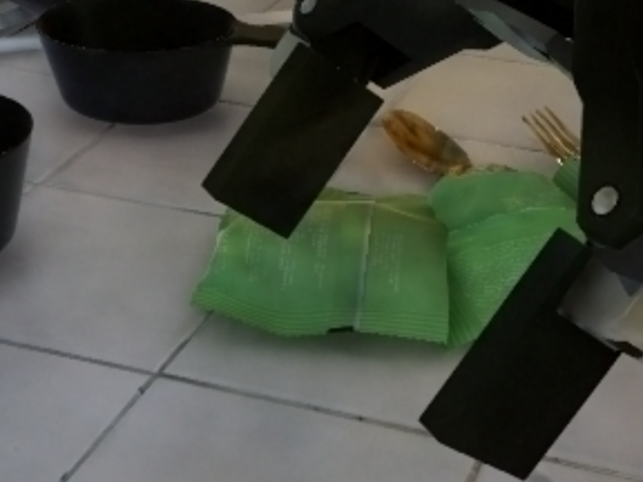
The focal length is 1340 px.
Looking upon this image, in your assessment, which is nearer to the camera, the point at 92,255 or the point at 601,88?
the point at 601,88

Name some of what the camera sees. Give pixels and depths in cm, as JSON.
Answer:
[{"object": "green packet", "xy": [338, 268], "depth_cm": 47.6}, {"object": "metal teaspoon", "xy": [405, 135], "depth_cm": 59.5}, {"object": "black measuring cup", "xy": [168, 59], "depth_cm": 60.0}]

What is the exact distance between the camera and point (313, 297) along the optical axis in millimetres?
469

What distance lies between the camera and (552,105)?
655mm

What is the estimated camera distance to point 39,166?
589 mm

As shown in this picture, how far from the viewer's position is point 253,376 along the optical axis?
1.461ft

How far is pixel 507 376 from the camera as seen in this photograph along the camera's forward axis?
0.202 metres

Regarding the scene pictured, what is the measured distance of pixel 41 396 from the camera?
0.435 m

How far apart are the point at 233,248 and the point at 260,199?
20.0 centimetres

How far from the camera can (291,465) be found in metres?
0.403

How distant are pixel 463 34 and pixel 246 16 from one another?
49.0 centimetres

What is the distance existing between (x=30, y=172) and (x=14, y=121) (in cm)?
6.0

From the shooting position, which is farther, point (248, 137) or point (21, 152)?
point (21, 152)

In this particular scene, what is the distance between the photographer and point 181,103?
0.619 m

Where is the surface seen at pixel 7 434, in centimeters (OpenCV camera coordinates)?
(-9.6, 5.9, 41.7)

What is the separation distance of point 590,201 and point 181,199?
37.7 centimetres

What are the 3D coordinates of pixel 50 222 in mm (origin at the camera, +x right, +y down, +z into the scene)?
(-108, -8, 542)
